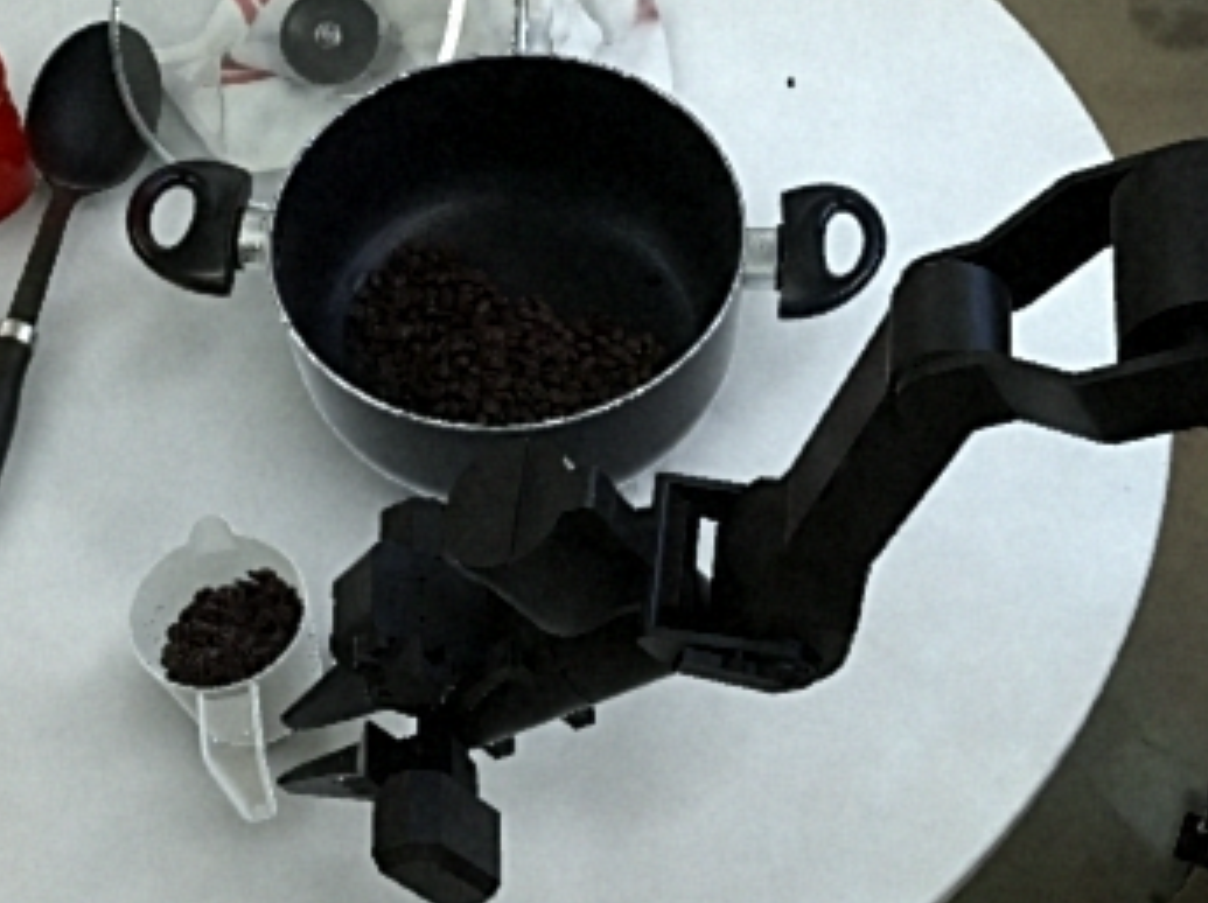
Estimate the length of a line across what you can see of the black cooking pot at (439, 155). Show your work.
Physical span ≈ 25.5 cm
Edges: (333, 426), (640, 80)
Apparent span = sqrt((640 - 333)^2 + (426 - 80)^2) = 463 px
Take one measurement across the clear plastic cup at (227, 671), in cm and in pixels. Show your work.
Physical span ≈ 7.1 cm
Edges: (178, 702), (311, 619)
Apparent span = sqrt((311 - 178)^2 + (702 - 619)^2) = 157 px
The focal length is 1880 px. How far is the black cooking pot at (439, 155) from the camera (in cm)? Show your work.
Distance = focal length * physical span / apparent span = 1880 * 25.5 / 463 = 103.5 cm
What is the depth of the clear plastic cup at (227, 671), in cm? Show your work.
Distance = focal length * physical span / apparent span = 1880 * 7.1 / 157 = 85.0 cm
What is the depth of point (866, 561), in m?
0.702
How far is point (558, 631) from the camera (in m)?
0.750
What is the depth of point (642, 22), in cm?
116.6
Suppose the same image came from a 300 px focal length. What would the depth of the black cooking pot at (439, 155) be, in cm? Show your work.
Distance = focal length * physical span / apparent span = 300 * 25.5 / 463 = 16.5 cm
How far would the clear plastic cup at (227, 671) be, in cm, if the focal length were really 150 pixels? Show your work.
Distance = focal length * physical span / apparent span = 150 * 7.1 / 157 = 6.8 cm
